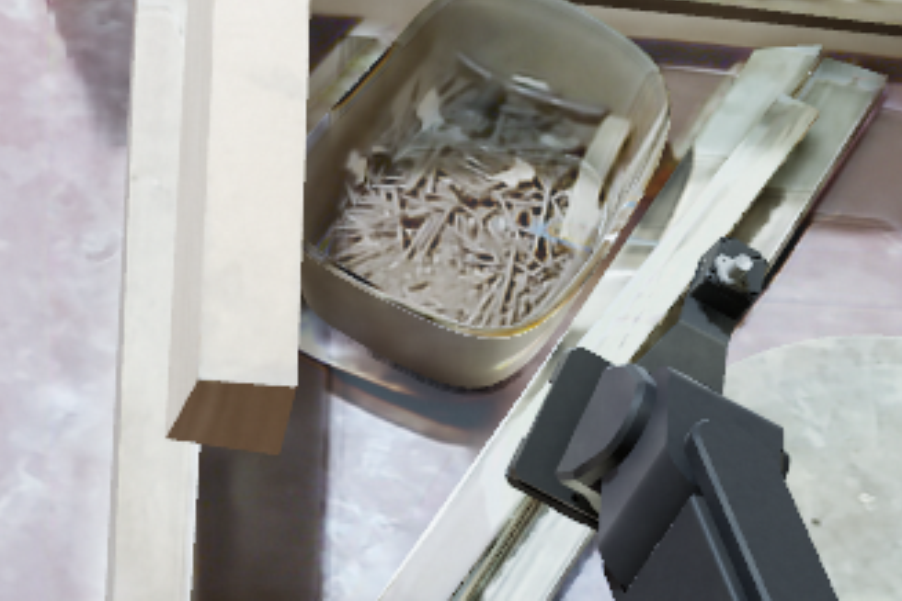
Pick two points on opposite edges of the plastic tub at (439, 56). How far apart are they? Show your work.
True size ≈ 15.8 cm
Edge pixels: (346, 91), (600, 264)
Apparent size = √((600 − 346)² + (264 − 91)²) = 307 px
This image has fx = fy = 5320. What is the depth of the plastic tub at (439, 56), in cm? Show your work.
Distance = focal length × true size / apparent size = 5320 × 15.8 / 307 = 273.8 cm
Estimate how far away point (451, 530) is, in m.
2.506
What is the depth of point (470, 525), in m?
2.510
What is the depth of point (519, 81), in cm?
272.0
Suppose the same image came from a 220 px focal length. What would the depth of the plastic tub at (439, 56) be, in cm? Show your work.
Distance = focal length × true size / apparent size = 220 × 15.8 / 307 = 11.3 cm
